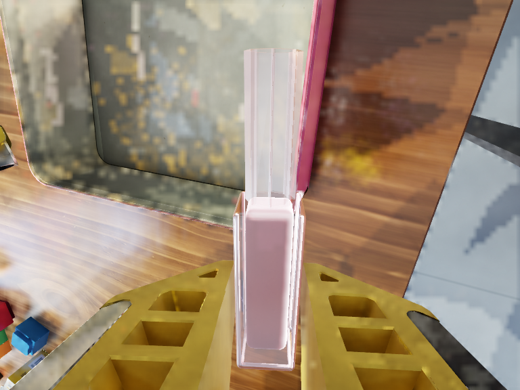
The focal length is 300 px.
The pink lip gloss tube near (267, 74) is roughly 1.7 centimeters across.
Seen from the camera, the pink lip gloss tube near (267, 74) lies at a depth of 6.2 centimeters.
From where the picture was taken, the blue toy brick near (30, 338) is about 36.3 centimeters away.
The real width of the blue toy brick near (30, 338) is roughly 4.4 centimeters.
